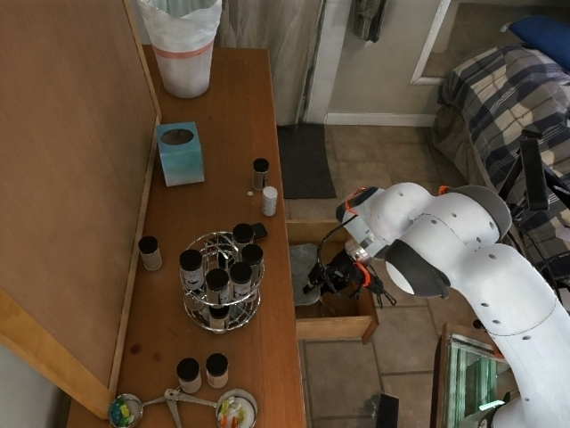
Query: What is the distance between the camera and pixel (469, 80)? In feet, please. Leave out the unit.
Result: 8
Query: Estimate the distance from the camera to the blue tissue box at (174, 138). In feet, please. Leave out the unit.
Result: 4
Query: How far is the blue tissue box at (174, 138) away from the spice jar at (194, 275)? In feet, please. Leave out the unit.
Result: 2
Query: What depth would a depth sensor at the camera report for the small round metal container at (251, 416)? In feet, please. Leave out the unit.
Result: 3
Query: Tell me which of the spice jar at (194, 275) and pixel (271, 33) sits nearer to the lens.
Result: spice jar at (194, 275)
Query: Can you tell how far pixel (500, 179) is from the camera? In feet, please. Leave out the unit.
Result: 7
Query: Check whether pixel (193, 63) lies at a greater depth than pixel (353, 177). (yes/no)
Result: No
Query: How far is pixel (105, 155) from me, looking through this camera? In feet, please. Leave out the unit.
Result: 3
